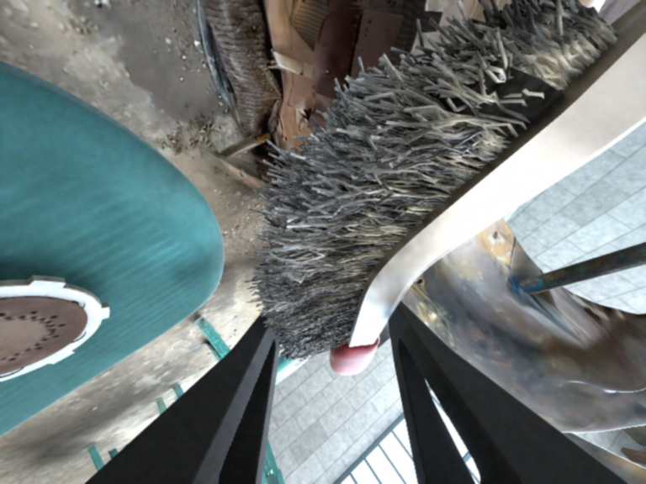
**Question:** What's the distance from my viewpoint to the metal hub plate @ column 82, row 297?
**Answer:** 202 mm.

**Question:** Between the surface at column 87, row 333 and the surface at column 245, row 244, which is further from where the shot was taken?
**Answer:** The surface at column 245, row 244.

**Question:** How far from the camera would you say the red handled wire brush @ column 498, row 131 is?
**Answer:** 40 mm.

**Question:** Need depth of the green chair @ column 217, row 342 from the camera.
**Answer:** 1167 mm.

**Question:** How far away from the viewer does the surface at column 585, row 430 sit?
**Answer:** 329 mm.

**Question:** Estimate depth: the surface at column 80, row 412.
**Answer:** 1141 mm.

